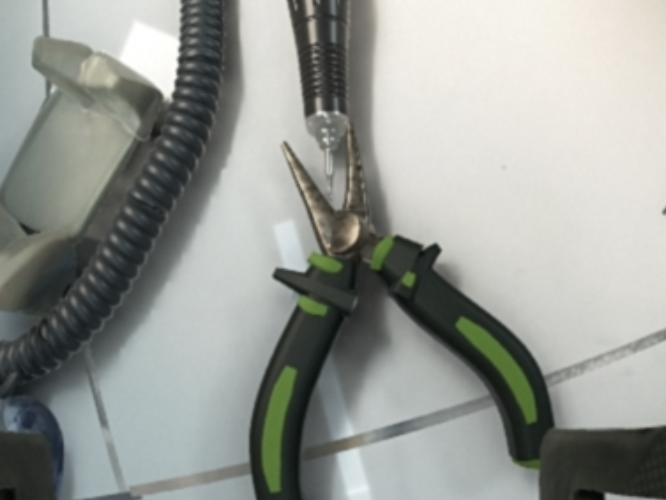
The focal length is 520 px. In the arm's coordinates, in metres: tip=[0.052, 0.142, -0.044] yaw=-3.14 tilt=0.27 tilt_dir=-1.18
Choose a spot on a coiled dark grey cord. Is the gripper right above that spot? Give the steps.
Coiled dark grey cord: pixel (200, 27)
Where the gripper would land: (317, 433)
Error right in the picture ≈ -0.035 m
Error up in the picture ≈ 0.123 m
Picture right, in the arm's axes = (cos(yaw), sin(yaw)) = (cos(-3.14), sin(-3.14)) = (-1.000, -0.002)
Picture up, in the arm's axes = (-sin(yaw), cos(yaw)) = (0.002, -1.000)
Move = error right × picture right + error up × picture up = -0.035 × (-1.000, -0.002) + 0.123 × (0.002, -1.000) = (0.035, -0.123) m
Goal = tip + move = (0.052, 0.142) + (0.035, -0.123) = (0.087, 0.019) m
Distance to move = √(0.035² + (-0.123)²) = 0.128 m
Lined up (within 0.02 m)? 0.128 ≥ 0.02, so no
